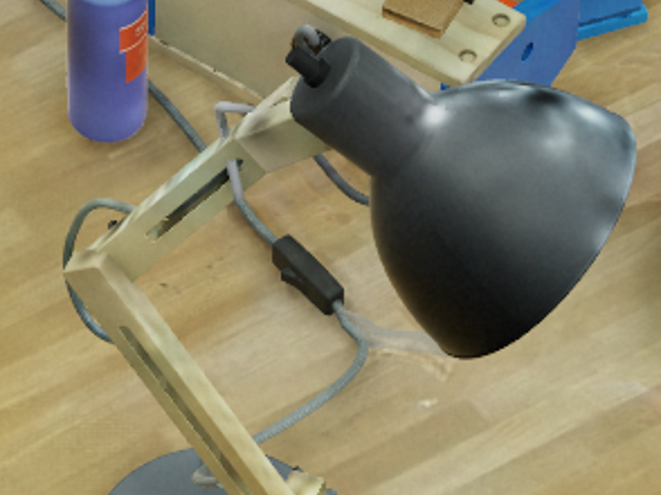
Prompt: From the camera, how far is the desk lamp @ (464, 208)? Report lengths in feet.
Response: 9.4 feet

Prompt: Under 5 feet from the camera, the spot at (338, 390)?
Response: no

Prompt: How far away does the grey power cord @ (286, 262) sit from the point where this was shot? Report lengths in feet.
Response: 11.2 feet

Prompt: Find the distance between the spot at (223, 327) and the camera. Report lengths in feet.
Response: 11.2 feet

Prompt: In this picture, how far from the camera is the spot at (360, 25)? Report lengths in feet.
Response: 11.2 feet

Prompt: Give me the range from the camera to the blue bottle @ (95, 104). Report lengths in feet.
Response: 11.4 feet

Prompt: Is the spot at (612, 59) less than 24 feet out from the lens?
Response: yes

